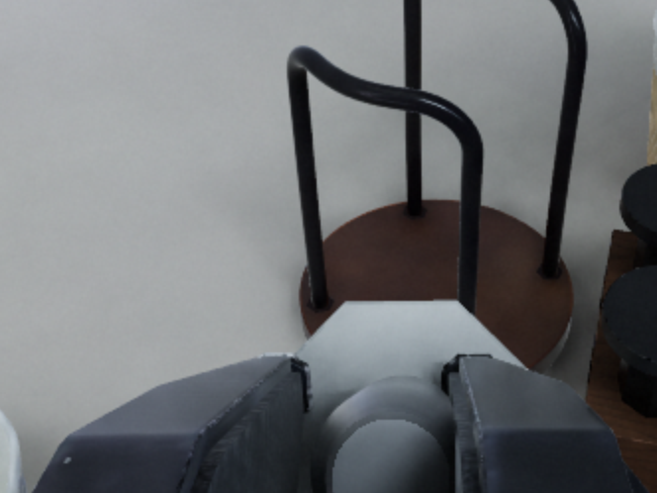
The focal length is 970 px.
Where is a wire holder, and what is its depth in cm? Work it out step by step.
Pixel: (527, 288)
Opposite edges: (295, 151), (571, 167)
Span in the image = sqrt((571 - 295)^2 + (167 - 151)^2) = 276 px
Actual span ≈ 9.6 cm
Distance = focal length * actual span / span in the image = 970 * 9.6 / 276 = 33.7 cm
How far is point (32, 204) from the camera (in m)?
0.419
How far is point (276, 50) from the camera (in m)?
0.513
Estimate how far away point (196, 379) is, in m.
0.063
